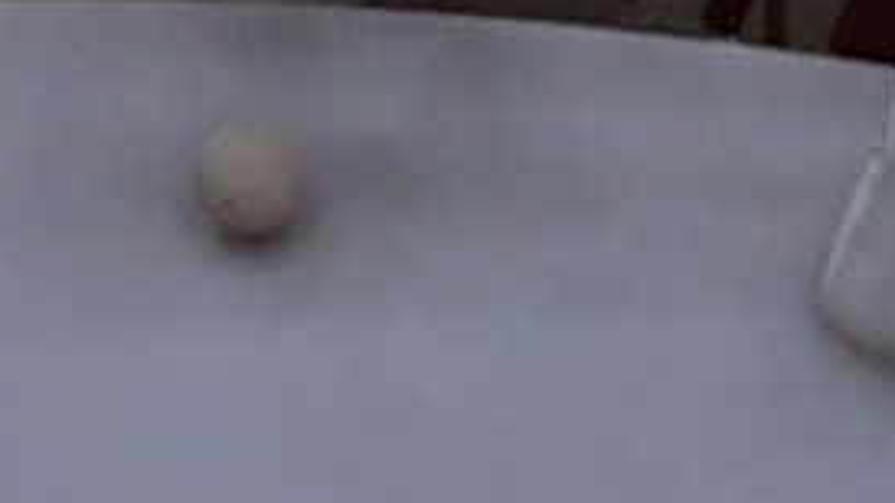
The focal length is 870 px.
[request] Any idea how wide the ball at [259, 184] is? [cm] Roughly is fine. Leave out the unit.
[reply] 4
